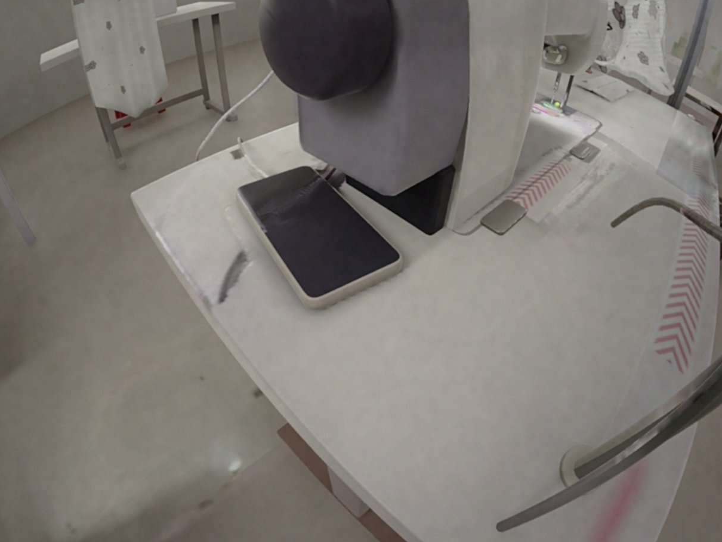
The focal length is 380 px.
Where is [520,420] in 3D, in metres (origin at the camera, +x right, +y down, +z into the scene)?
(0.095, 0.089, 0.200)

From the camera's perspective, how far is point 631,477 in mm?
166

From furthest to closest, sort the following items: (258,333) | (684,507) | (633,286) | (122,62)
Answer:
(122,62) → (684,507) → (633,286) → (258,333)

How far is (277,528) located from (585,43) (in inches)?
45.13

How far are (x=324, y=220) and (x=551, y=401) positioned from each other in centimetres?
21.3

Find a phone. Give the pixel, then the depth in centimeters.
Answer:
(300, 199), 31.8 centimeters

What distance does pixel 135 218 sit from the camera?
155.0 cm

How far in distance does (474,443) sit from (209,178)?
34.0cm

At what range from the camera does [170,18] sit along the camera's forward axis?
146.9 cm

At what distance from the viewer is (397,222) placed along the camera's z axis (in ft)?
1.049

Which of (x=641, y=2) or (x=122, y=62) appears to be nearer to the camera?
(x=641, y=2)

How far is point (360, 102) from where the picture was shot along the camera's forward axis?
0.709 feet

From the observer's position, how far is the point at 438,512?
0.165 metres

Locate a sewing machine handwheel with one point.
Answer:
(306,48)

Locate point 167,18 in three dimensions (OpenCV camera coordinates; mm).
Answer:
(-991, -1289, 1456)

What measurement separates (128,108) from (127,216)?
0.519 meters

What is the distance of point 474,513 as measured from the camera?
164 mm

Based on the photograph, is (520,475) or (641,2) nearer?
(520,475)

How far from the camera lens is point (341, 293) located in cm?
25.4
